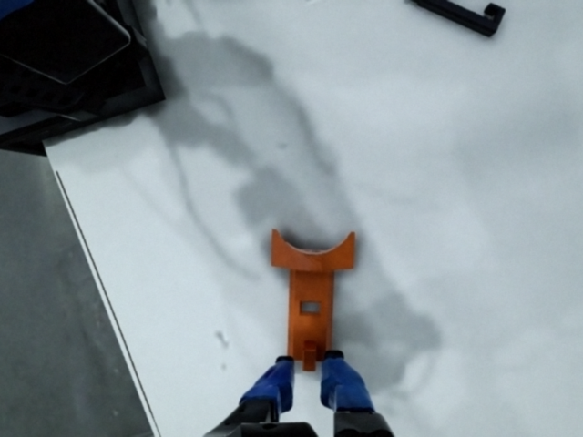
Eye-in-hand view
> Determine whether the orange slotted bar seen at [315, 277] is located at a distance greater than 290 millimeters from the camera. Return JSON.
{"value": false}
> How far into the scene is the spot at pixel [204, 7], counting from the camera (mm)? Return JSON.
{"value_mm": 198}
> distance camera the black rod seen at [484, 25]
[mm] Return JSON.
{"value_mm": 180}
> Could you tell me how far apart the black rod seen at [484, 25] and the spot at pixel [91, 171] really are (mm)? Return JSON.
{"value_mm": 258}
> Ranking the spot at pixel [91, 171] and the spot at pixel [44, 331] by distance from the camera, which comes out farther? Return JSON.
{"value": "spot at pixel [44, 331]"}
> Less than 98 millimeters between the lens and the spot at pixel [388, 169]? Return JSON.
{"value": false}
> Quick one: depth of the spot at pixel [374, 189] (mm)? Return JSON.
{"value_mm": 198}
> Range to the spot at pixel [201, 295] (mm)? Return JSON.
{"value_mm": 209}
